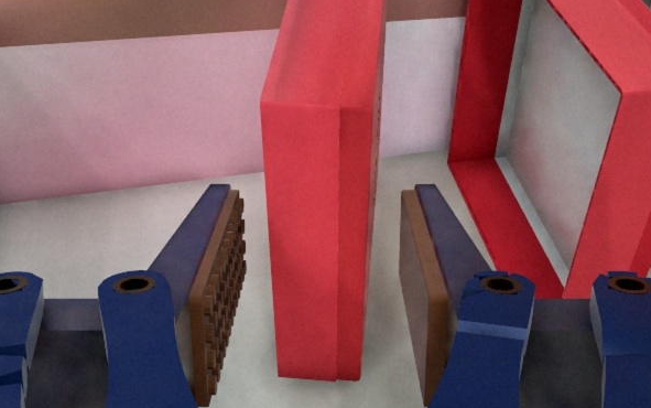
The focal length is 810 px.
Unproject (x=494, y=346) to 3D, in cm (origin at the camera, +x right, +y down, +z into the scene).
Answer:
(2.1, 1.7, 9.8)

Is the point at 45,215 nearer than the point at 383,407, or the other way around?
the point at 383,407

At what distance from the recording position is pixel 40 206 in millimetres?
267

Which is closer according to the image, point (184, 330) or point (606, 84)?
point (184, 330)

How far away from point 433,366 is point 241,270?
58 mm

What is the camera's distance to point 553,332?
11.2cm

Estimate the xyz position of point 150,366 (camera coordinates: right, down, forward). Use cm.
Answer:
(-2.0, 1.9, 9.4)

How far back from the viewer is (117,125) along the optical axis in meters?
0.258

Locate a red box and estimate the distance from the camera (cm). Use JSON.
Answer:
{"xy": [337, 73], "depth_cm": 16.4}

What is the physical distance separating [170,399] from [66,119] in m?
0.184

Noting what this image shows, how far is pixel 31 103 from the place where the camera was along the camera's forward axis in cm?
24.7

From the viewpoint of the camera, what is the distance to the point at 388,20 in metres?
0.252

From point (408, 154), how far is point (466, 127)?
2.5 centimetres

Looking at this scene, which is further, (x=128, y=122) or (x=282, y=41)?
(x=128, y=122)

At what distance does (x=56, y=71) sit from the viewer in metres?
0.242

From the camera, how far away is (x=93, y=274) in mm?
244

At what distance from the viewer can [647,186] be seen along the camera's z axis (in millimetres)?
179

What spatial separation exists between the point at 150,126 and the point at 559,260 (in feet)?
0.445
